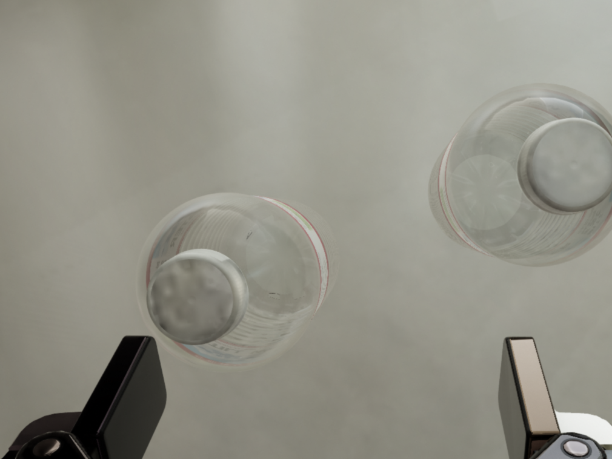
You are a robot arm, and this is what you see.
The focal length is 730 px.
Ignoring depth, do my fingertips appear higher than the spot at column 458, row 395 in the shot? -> yes
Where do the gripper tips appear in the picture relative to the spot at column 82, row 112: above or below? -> below
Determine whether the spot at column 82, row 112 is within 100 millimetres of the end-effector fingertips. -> no
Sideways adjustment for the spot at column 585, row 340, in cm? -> right: 12.5 centimetres
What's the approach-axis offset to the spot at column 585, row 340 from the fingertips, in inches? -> 7.0 inches
